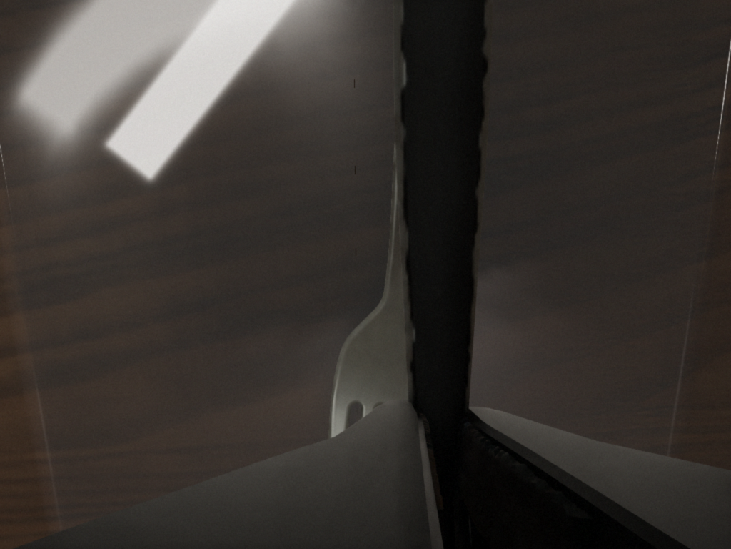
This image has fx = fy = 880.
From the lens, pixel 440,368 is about 10.1 centimetres away.
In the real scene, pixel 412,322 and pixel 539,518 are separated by 4.1 centimetres, point to point.
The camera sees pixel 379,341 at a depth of 20.2 centimetres.
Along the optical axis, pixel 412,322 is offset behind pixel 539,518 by 3.8 centimetres.
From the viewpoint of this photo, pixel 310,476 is 5.5 centimetres away.
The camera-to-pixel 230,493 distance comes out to 5.0 centimetres.
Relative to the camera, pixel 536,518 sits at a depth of 6.3 centimetres.
